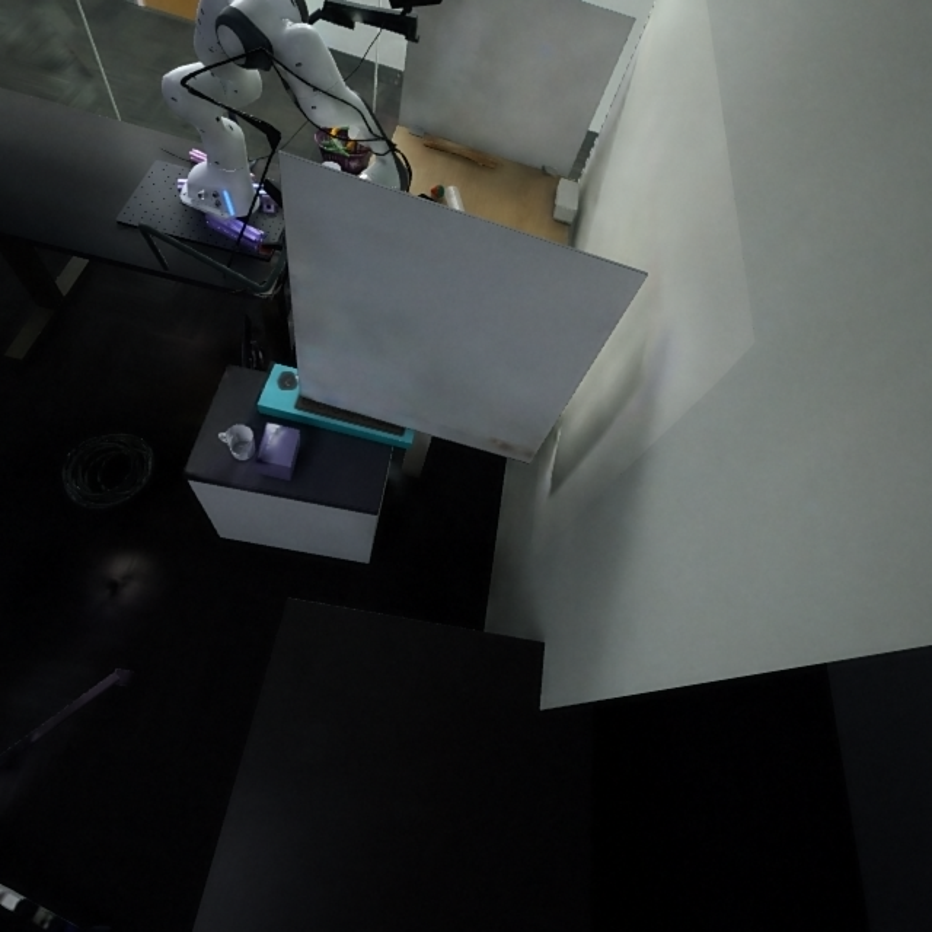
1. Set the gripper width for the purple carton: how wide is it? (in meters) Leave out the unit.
0.10
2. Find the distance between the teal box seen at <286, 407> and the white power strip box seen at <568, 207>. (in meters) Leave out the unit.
1.28
